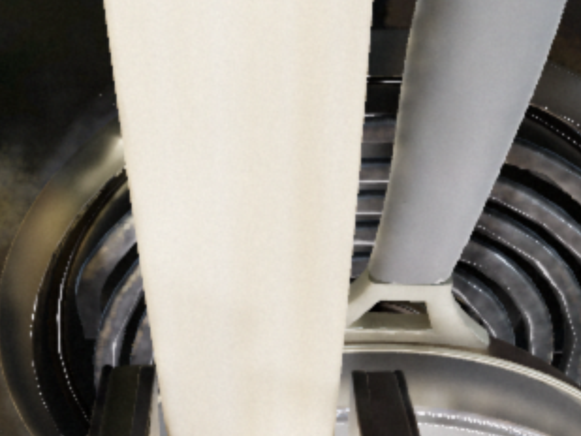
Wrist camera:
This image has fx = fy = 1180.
range to the surface at (x=574, y=207) = 40.7 centimeters
distance the wooden utensil located at (x=258, y=170) to the grey frying pan located at (x=440, y=156) = 13.5 centimeters
the surface at (x=151, y=305) depth estimate = 13.4 centimeters
the surface at (x=96, y=27) compared to the wooden utensil located at (x=258, y=170), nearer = The wooden utensil located at (x=258, y=170)
camera range to the grey frying pan located at (x=440, y=156) = 25.3 centimeters
